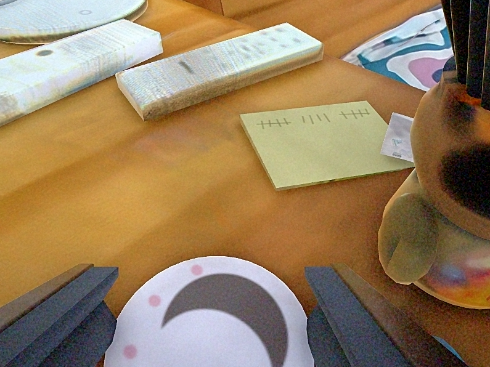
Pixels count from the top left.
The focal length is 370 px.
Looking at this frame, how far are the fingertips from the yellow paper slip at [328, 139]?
approximately 4.4 in

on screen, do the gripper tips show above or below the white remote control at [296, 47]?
below

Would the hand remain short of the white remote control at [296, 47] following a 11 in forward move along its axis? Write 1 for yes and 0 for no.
0

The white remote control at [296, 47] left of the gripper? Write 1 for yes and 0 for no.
0

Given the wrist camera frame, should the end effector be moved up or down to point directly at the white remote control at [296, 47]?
up

